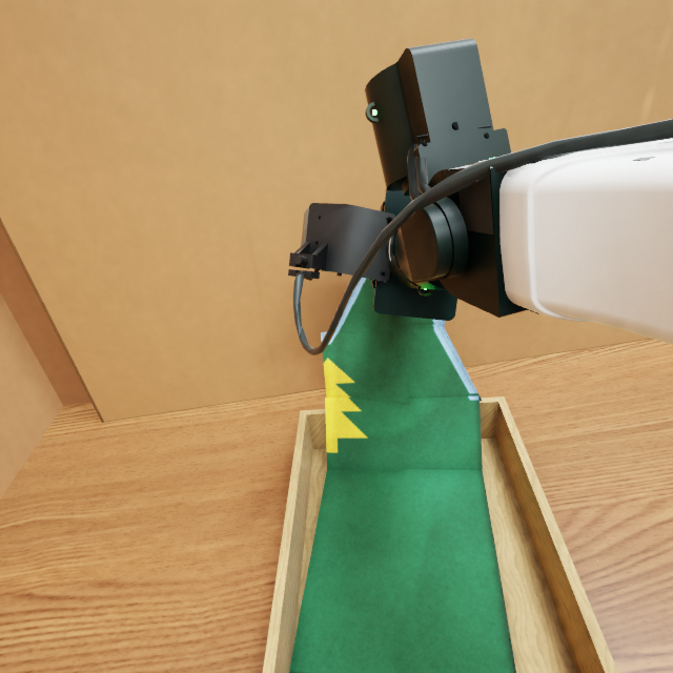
what is distance of the spot at pixel [168, 429] to the camera
Use centimeters. -> 61.3 cm
how far away is the spot at pixel [413, 434] from the spot at pixel [636, 618]
Use centimeters. -> 22.9 cm
Roughly how far is the spot at pixel [168, 429] from the spot at pixel [504, 476] in the actual scene (centimeters)? -> 41.1 cm
between the spot at pixel [504, 476] and the spot at pixel [580, 606] which is further from camera -> the spot at pixel [504, 476]
